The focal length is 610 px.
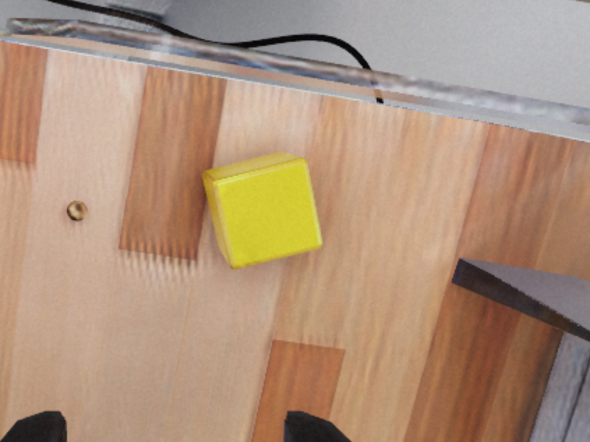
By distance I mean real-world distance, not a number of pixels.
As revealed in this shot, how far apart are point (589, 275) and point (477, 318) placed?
0.04 meters

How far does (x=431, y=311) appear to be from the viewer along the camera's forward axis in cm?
24.1

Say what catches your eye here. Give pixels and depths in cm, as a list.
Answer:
- yellow cube [275, 221]: 18.9 cm

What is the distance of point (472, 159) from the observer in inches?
9.21

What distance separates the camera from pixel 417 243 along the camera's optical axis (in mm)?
235

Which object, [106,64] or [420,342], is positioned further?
[420,342]

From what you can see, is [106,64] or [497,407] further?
[497,407]

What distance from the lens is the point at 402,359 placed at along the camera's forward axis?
0.795 feet

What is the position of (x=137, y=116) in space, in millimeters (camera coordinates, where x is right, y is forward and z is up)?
(-53, 200, 35)

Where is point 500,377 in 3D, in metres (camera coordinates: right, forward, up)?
(0.074, 0.254, -0.059)

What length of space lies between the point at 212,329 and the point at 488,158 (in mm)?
113

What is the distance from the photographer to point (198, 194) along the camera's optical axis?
8.30 inches

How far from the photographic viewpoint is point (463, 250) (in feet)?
0.79

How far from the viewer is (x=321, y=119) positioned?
8.55 inches

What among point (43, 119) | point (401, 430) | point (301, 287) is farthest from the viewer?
point (401, 430)

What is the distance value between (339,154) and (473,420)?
0.12 m

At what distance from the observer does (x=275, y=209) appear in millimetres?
188

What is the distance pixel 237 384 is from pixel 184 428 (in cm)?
2.7
